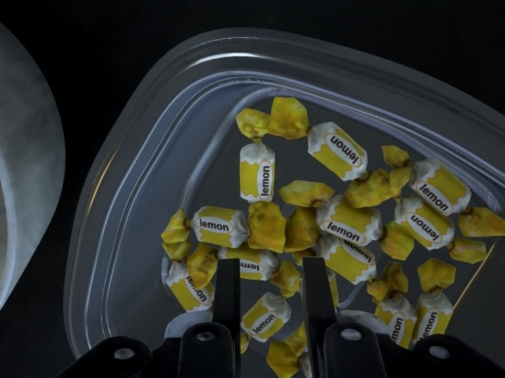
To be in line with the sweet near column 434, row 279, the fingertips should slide three inches to the right.
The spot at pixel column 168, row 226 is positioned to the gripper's left.
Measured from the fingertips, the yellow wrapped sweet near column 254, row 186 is two inches away.
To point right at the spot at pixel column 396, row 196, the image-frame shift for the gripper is up.
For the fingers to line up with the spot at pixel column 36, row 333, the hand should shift five inches to the left.
